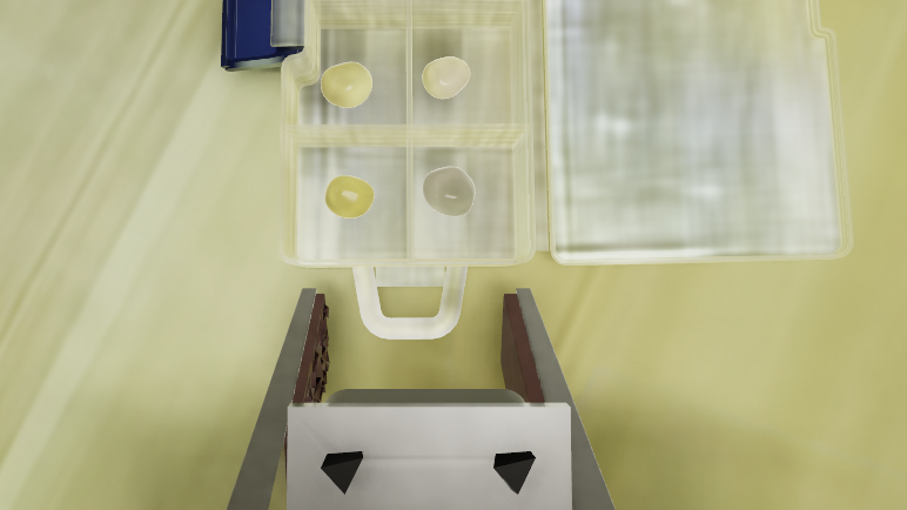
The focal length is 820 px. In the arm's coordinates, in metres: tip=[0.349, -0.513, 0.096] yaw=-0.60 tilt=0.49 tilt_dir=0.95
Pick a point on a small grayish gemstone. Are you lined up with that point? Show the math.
Small grayish gemstone: pixel (451, 187)
Spot straight below the gripper: (415, 324)
Offset right in the image ≈ 0.010 m
Offset up in the image ≈ 0.036 m
Image right, in the arm's axes = (cos(yaw), sin(yaw)) = (cos(-0.60), sin(-0.60)) = (0.825, -0.565)
Image up, in the arm's axes = (-sin(yaw), cos(yaw)) = (0.565, 0.825)
Move = offset right · image right + offset up · image up = 0.010 · (0.825, -0.565) + 0.036 · (0.565, 0.825) = (0.029, 0.024) m
Target = tip + move = (0.349, -0.513) + (0.029, 0.024) = (0.378, -0.489) m
Length of the move = √(0.029² + 0.024²) = 0.038 m
Lined up (within 0.02 m)? 0.038 ≥ 0.02, so no
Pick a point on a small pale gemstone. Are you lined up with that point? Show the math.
Small pale gemstone: pixel (448, 81)
Spot straight below the gripper: (415, 324)
Offset right in the image ≈ 0.010 m
Offset up in the image ≈ 0.065 m
Image right, in the arm's axes = (cos(yaw), sin(yaw)) = (cos(-0.60), sin(-0.60)) = (0.825, -0.565)
Image up, in the arm's axes = (-sin(yaw), cos(yaw)) = (0.565, 0.825)
Move = offset right · image right + offset up · image up = 0.010 · (0.825, -0.565) + 0.065 · (0.565, 0.825) = (0.045, 0.048) m
Target = tip + move = (0.349, -0.513) + (0.045, 0.048) = (0.394, -0.465) m
Length of the move = √(0.045² + 0.048²) = 0.066 m
Lined up (within 0.02 m)? 0.066 ≥ 0.02, so no
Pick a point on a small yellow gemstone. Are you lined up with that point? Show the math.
Small yellow gemstone: pixel (357, 195)
Spot straight below the gripper: (415, 324)
Offset right in the image ≈ -0.015 m
Offset up in the image ≈ 0.034 m
Image right, in the arm's axes = (cos(yaw), sin(yaw)) = (cos(-0.60), sin(-0.60)) = (0.825, -0.565)
Image up, in the arm's axes = (-sin(yaw), cos(yaw)) = (0.565, 0.825)
Move = offset right · image right + offset up · image up = -0.015 · (0.825, -0.565) + 0.034 · (0.565, 0.825) = (0.007, 0.037) m
Target = tip + move = (0.349, -0.513) + (0.007, 0.037) = (0.356, -0.476) m
Length of the move = √(0.007² + 0.037²) = 0.038 m
Lined up (within 0.02 m)? 0.038 ≥ 0.02, so no
